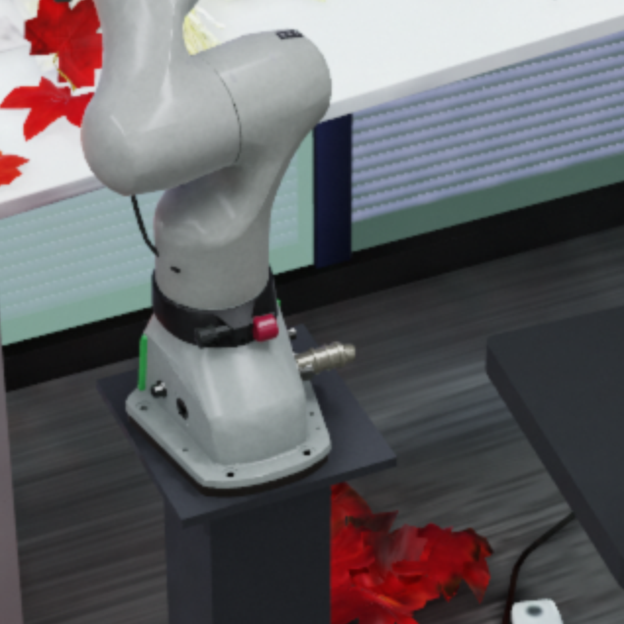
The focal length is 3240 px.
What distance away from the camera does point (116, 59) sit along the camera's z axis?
2989mm

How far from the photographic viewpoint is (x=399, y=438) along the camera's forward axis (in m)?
4.387

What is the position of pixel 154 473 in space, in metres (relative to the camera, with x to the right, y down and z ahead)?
(-0.153, 0.157, 3.165)

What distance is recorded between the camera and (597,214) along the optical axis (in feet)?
15.538

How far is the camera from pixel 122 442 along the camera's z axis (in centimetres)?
438.4

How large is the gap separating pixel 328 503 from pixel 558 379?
23.04 inches

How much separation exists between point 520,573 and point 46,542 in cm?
61.6

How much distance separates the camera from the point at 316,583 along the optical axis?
3.314m

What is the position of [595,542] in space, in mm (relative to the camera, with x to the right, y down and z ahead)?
(315, 256, 3595)

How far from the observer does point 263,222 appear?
10.139 feet

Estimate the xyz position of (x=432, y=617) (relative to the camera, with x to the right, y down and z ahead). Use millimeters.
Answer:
(153, 386, 4111)

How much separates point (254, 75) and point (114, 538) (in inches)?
52.88

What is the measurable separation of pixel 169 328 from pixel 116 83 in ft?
0.924

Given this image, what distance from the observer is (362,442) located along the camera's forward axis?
10.501 feet

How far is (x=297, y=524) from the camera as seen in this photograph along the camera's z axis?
10.675 feet

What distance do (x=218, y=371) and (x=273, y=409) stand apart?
64 mm

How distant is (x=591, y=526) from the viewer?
3.596 m
